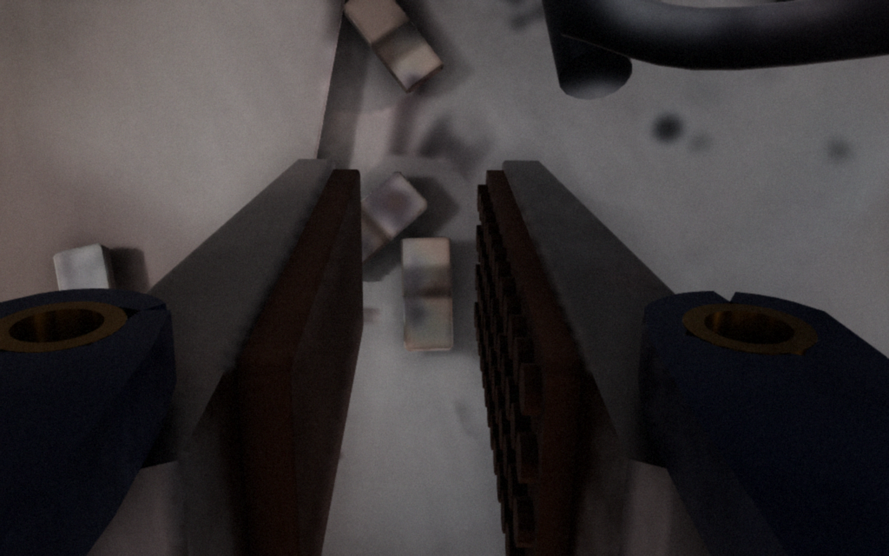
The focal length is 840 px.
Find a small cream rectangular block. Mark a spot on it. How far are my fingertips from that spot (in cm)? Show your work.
Where the fingertips would meet: at (418, 256), depth ≈ 9.9 cm
Small cream rectangular block: at (424, 294), depth ≈ 11.3 cm
Forward = object depth − fingertip depth = 11.3 − 9.9 = 1.4 cm
Right of the fingertips ≈ 0.0 cm
Down from the fingertips ≈ 0.5 cm
Distance = √(forward² + right² + down²) = √(1.4² + 0.0² + 0.5²) = 1.5 cm
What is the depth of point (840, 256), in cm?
11.8
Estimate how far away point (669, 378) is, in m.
0.035
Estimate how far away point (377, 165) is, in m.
0.119
